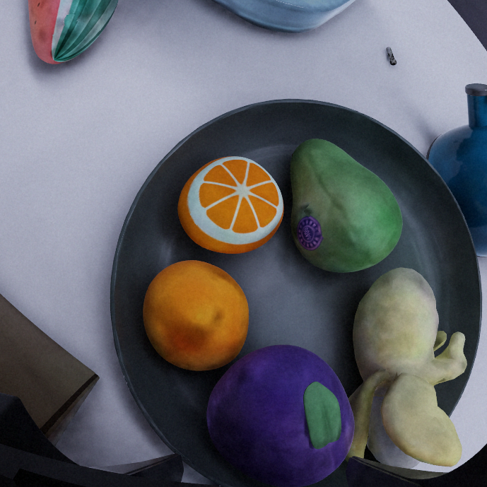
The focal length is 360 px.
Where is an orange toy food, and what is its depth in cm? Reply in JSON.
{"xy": [191, 301], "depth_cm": 15.9}
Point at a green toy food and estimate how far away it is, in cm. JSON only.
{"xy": [334, 186], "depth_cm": 18.5}
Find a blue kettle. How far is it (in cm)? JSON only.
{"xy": [477, 145], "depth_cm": 23.4}
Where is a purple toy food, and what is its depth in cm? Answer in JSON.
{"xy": [300, 440], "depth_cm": 14.5}
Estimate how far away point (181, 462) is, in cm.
13.9
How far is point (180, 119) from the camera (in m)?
0.223
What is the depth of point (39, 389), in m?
0.109
